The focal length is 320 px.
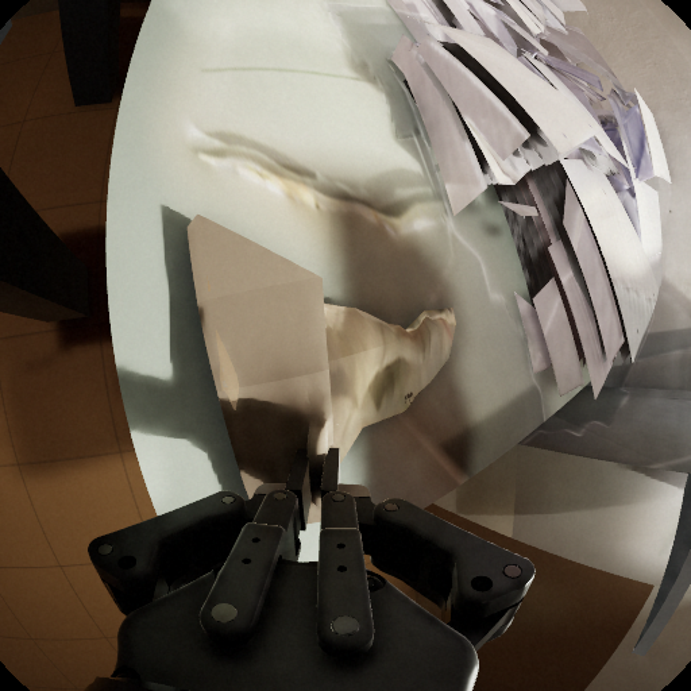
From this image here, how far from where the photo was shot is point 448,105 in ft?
0.712

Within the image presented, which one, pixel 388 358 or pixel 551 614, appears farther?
pixel 551 614

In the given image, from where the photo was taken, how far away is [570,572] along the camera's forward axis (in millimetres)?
575

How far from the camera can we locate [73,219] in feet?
2.033

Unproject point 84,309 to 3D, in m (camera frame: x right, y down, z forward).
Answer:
(-0.651, -0.089, 0.617)

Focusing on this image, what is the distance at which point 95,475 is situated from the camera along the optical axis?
2.140 feet

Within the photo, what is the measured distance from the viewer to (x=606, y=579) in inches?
18.68

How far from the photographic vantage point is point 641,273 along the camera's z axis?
10.29 inches

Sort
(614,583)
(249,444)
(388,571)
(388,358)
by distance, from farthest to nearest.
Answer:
(614,583) → (388,358) → (249,444) → (388,571)

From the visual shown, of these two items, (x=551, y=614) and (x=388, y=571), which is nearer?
(x=388, y=571)

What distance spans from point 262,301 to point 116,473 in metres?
0.883

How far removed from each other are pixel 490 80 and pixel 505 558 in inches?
12.33

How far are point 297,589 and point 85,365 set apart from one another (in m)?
0.898

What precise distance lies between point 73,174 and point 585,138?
1.123 meters

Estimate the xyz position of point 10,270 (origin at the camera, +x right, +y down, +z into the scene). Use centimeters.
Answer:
(-42.6, -9.5, 24.2)

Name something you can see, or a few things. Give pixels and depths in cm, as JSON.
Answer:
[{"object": "beige sheet", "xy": [259, 332], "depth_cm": 15.0}]

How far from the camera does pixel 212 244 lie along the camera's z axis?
144 millimetres

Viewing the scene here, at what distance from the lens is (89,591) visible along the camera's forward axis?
0.576 m
